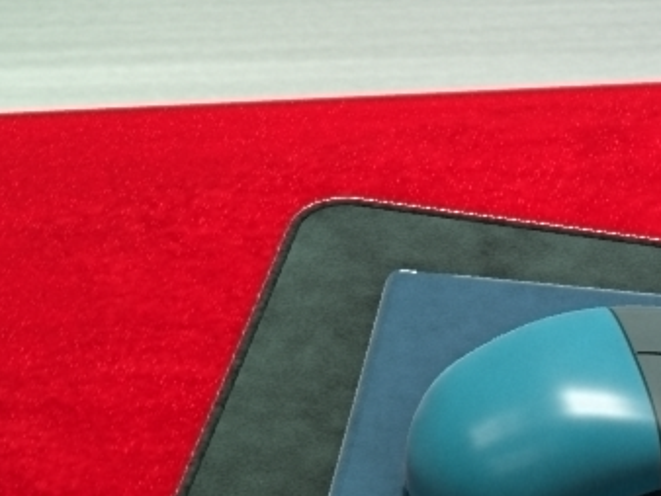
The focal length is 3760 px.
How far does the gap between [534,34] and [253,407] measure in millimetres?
1473

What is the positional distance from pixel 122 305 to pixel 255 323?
37mm

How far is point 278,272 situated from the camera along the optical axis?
3.200ft

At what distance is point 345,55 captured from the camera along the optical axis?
2373 millimetres

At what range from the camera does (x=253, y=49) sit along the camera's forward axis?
7.805 feet

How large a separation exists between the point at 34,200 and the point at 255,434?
0.117 m

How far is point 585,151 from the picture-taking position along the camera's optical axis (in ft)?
3.348

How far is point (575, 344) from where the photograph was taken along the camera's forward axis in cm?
85.8

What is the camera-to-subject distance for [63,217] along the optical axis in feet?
3.282

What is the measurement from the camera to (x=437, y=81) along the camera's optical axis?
7.707ft

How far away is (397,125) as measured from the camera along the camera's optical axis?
3.383 feet

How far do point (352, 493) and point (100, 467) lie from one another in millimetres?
74

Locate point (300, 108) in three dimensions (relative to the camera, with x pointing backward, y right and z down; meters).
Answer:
(-1.038, -0.008, -0.039)

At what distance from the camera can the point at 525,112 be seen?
103.5 cm

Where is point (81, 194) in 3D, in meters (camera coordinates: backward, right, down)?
(-1.008, -0.067, -0.014)

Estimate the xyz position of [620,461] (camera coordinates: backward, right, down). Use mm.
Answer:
(-840, 65, 48)

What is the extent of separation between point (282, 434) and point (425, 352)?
4.1 cm
